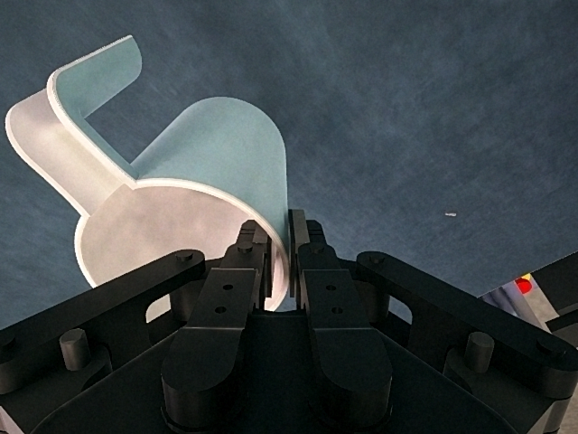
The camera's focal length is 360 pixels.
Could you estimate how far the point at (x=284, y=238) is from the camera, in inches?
Roughly 5.2 in
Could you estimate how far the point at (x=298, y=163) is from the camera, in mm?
Roughly 283 mm
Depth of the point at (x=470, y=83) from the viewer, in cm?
Roughly 24.1 cm
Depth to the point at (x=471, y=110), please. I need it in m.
Roughly 0.252 m
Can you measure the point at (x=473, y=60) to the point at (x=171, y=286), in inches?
Roughly 9.2 in
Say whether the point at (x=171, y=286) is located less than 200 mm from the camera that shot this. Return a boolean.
True
